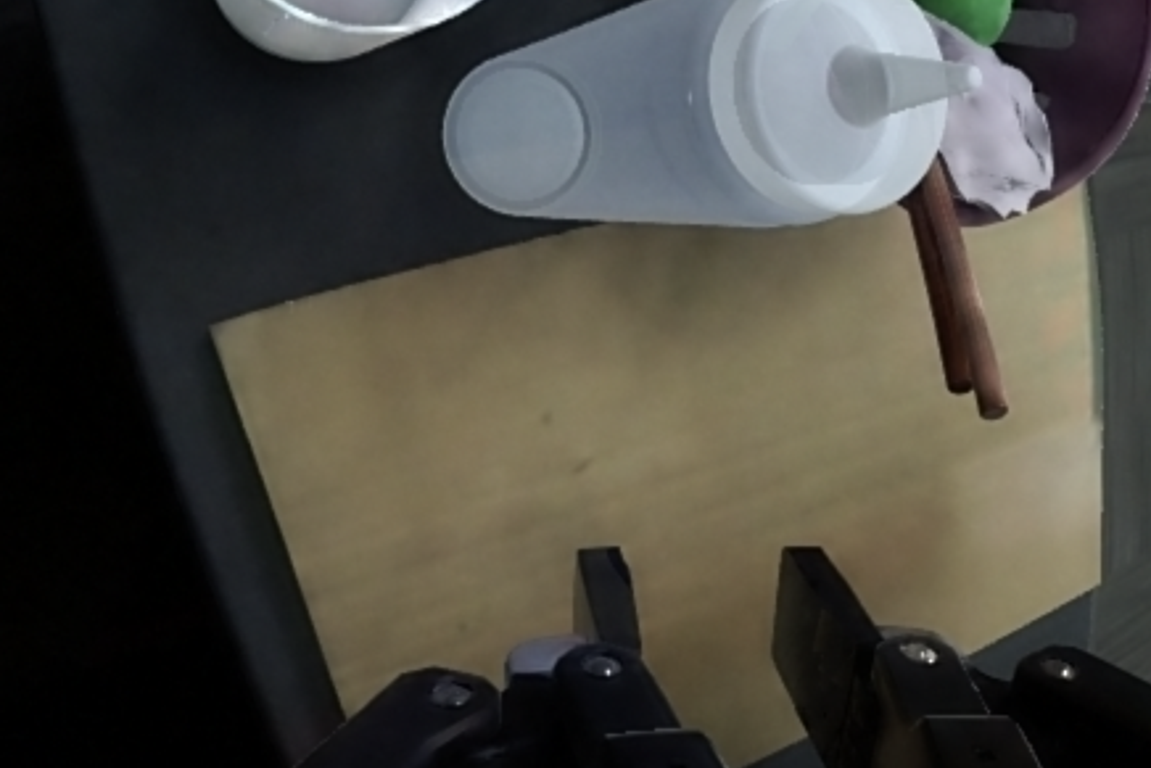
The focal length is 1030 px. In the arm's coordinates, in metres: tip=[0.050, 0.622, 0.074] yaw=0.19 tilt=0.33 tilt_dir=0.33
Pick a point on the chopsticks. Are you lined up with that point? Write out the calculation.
Chopsticks: at (951, 368)
Spot straight below the gripper: (433, 404)
Offset right in the image ≈ 0.090 m
Offset up in the image ≈ 0.029 m
Image right, in the arm's axes = (cos(yaw), sin(yaw)) = (cos(0.19), sin(0.19)) = (0.982, 0.189)
Image up, in the arm's axes = (-sin(yaw), cos(yaw)) = (-0.189, 0.982)
Move = offset right × image right + offset up × image up = 0.090 × (0.982, 0.189) + 0.029 × (-0.189, 0.982) = (0.083, 0.045) m
Target = tip + move = (0.050, 0.622) + (0.083, 0.045) = (0.133, 0.667) m
Length of the move = √(0.083² + 0.045²) = 0.094 m
Lined up (within 0.02 m)? 0.094 ≥ 0.02, so no
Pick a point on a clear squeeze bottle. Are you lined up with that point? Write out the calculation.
Clear squeeze bottle: at (761, 112)
Spot straight below the gripper: (433, 404)
Offset right in the image ≈ 0.009 m
Offset up in the image ≈ 0.081 m
Image right, in the arm's axes = (cos(yaw), sin(yaw)) = (cos(0.19), sin(0.19)) = (0.982, 0.189)
Image up, in the arm's axes = (-sin(yaw), cos(yaw)) = (-0.189, 0.982)
Move = offset right × image right + offset up × image up = 0.009 × (0.982, 0.189) + 0.081 × (-0.189, 0.982) = (-0.006, 0.081) m
Target = tip + move = (0.050, 0.622) + (-0.006, 0.081) = (0.044, 0.703) m
Length of the move = √((-0.006)² + 0.081²) = 0.081 m
Lined up (within 0.02 m)? 0.081 ≥ 0.02, so no
